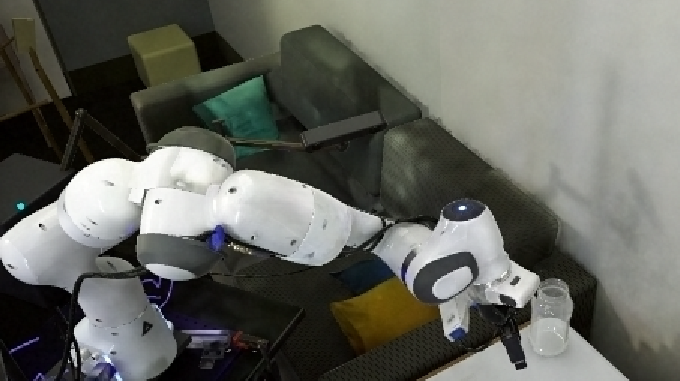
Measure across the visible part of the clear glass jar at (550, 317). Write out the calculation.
Real size ≈ 17.5 cm
Edges: (547, 356), (554, 277)
Size in the image = sqrt((554 - 547)^2 + (356 - 277)^2) = 79 px
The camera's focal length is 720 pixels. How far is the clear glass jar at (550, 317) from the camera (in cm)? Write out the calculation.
Distance = focal length * real size / size in the image = 720 * 17.5 / 79 = 159.5 cm
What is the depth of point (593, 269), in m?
1.821
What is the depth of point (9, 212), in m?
1.489
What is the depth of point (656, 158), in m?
1.472
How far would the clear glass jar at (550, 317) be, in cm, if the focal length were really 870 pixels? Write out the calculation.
Distance = focal length * real size / size in the image = 870 * 17.5 / 79 = 192.7 cm
